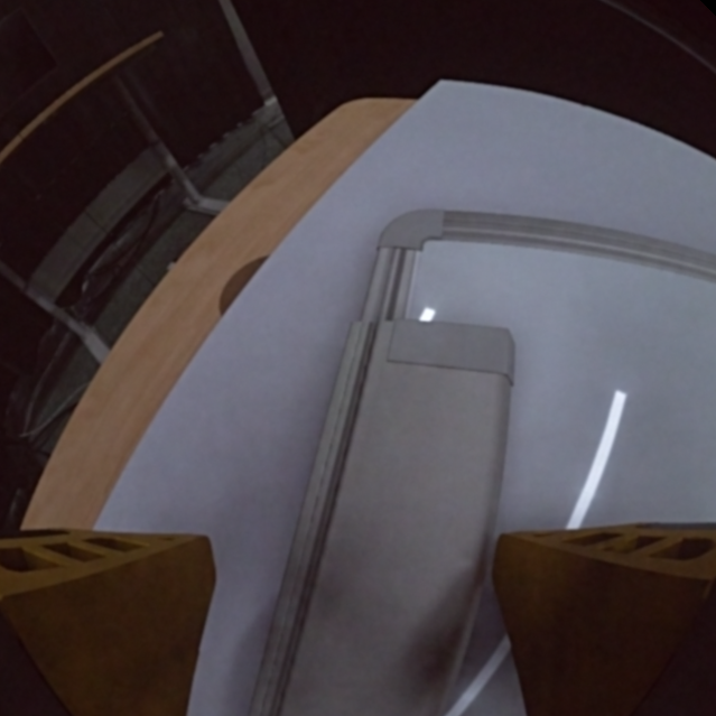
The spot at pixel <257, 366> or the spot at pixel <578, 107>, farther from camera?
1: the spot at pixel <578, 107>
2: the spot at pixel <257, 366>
1
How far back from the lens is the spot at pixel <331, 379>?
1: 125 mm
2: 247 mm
1
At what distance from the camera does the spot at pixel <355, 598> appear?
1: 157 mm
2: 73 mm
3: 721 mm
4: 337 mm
2
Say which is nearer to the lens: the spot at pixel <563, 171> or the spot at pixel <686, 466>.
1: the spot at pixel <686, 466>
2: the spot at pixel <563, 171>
1
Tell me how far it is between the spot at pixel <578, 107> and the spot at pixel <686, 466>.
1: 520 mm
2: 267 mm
2
